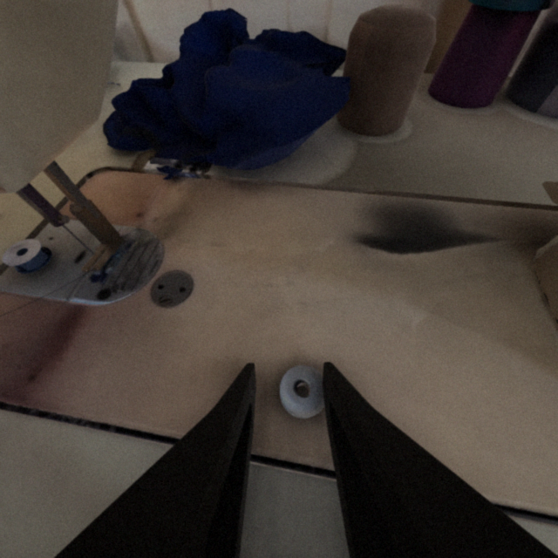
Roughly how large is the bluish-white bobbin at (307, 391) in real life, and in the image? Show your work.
Actual size ≈ 1.9 cm
Endpoints: (280, 391), (323, 391)
Apparent size = 323 - 280 = 43 px
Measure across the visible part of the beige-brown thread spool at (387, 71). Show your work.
Actual size ≈ 6.4 cm
Endpoints: (346, 55), (419, 83)
Apparent size = √((419 - 346)² + (83 - 55)²) = 78 px
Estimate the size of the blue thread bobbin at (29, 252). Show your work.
Actual size ≈ 2.3 cm
Endpoints: (18, 272), (37, 239)
Apparent size = √((37 - 18)² + (272 - 239)²) = 38 px
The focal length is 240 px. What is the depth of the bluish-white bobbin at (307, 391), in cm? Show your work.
Distance from the camera = focal length · actual size / apparent size = 240 · 1.9 / 43 = 10.6 cm
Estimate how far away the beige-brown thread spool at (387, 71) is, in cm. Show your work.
Distance from the camera = focal length · actual size / apparent size = 240 · 6.4 / 78 = 19.7 cm
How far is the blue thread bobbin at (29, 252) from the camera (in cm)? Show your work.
Distance from the camera = focal length · actual size / apparent size = 240 · 2.3 / 38 = 14.5 cm
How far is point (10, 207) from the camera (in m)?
0.185
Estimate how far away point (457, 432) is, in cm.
10.5
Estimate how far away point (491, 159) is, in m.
0.206
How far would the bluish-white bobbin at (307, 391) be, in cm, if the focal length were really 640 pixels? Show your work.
Distance from the camera = focal length · actual size / apparent size = 640 · 1.9 / 43 = 28.3 cm
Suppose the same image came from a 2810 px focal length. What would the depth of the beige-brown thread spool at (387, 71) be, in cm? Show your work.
Distance from the camera = focal length · actual size / apparent size = 2810 · 6.4 / 78 = 230.6 cm
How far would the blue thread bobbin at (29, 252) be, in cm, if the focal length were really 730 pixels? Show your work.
Distance from the camera = focal length · actual size / apparent size = 730 · 2.3 / 38 = 44.2 cm
